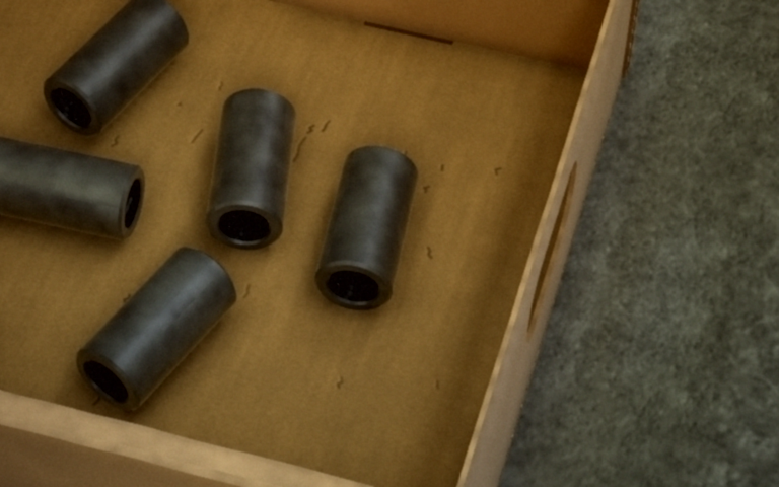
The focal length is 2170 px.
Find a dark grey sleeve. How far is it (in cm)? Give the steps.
Pixel: (122, 363)
Endpoints: (95, 392), (219, 264)
Span in pixels = sqrt((219 - 95)**2 + (392 - 264)**2) = 178 px
True span ~ 3.9 cm
Distance from the camera = focal length * true span / span in pixels = 2170 * 3.9 / 178 = 47.5 cm
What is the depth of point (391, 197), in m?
0.498
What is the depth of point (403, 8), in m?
0.548
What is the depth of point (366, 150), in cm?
50.5
